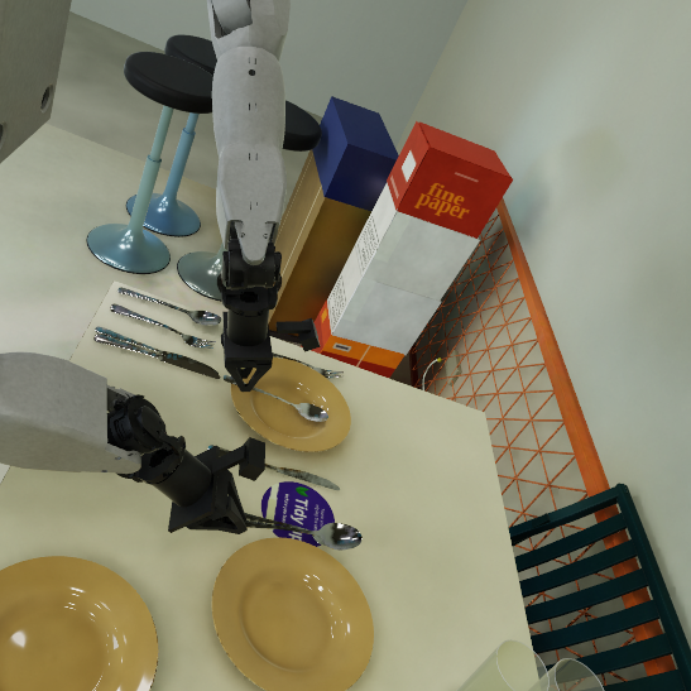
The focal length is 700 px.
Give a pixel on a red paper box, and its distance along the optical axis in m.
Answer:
(460,188), 2.078 m

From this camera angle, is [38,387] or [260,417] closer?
[38,387]

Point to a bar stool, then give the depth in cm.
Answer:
[186, 89], 222.2 cm

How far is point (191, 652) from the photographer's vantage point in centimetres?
85.7

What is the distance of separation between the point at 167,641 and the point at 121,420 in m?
0.29

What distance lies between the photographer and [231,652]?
0.85m

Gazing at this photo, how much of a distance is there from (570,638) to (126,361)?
896 millimetres

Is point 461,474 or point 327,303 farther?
point 327,303

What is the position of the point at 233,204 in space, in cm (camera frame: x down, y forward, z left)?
(-18.3, 89.9, 14.5)

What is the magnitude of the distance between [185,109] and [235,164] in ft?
4.72

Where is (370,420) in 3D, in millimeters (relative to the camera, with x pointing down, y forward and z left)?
(139, 1329, -47)

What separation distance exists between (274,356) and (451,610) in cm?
55.5

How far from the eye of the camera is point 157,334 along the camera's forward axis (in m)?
1.26

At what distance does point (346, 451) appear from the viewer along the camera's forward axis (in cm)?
123.7

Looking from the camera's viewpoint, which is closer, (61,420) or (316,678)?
(61,420)

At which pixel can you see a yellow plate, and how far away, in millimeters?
(20, 634), 779 millimeters

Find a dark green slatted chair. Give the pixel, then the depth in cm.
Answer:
[654,608], 119.1 cm

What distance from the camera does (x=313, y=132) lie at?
2385mm

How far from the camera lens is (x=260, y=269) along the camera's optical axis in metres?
0.90

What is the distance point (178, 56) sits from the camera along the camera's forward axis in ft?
8.06

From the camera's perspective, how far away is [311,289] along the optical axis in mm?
2546
